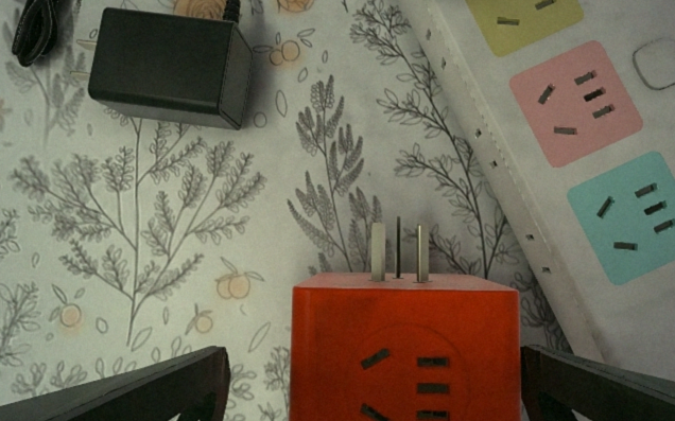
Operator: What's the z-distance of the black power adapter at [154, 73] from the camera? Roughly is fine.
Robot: approx. 15 centimeters
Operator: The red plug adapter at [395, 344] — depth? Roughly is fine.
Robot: approx. 10 centimeters
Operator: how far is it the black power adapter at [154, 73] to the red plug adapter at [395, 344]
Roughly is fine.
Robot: approx. 12 centimeters
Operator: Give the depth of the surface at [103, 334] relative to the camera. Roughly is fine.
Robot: approx. 17 centimeters
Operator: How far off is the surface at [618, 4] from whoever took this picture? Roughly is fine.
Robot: approx. 13 centimeters
